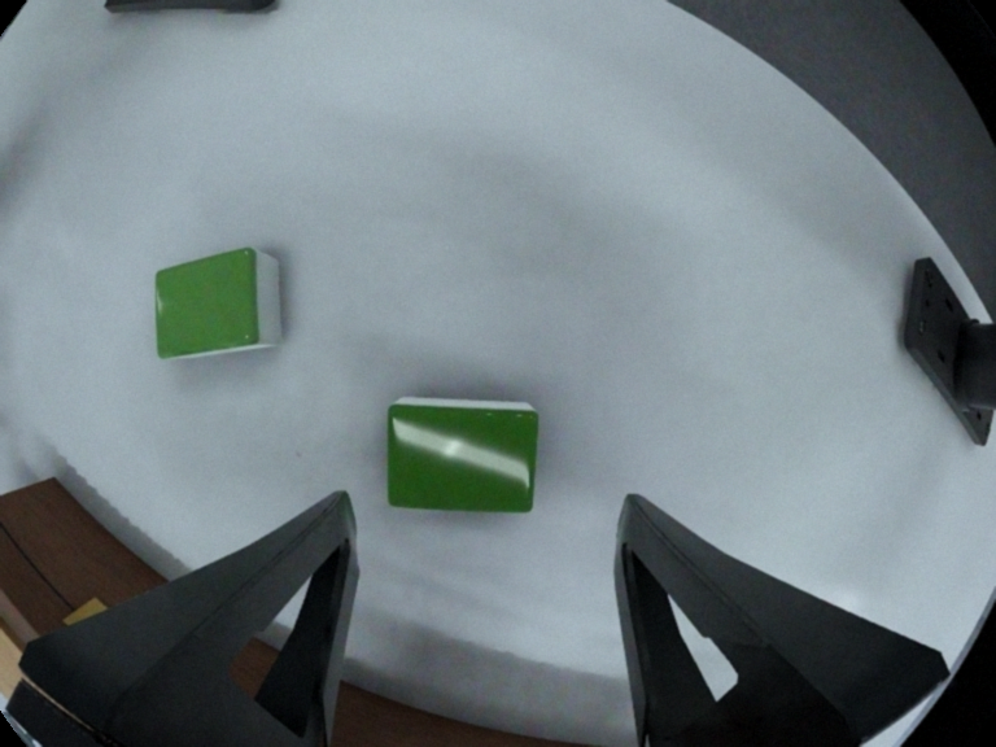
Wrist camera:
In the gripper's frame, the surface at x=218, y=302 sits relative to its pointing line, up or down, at 42 mm up.
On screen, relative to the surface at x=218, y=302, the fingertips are lower.
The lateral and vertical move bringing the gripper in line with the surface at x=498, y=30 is 6 mm to the right and 159 mm up.
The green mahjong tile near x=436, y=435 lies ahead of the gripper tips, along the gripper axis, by 44 mm.
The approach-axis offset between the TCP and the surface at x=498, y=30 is 139 mm.
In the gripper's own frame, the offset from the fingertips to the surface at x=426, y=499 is 21 mm to the left, 26 mm down and 35 mm forward.
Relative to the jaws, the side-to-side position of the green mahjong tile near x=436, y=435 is 17 mm to the left.
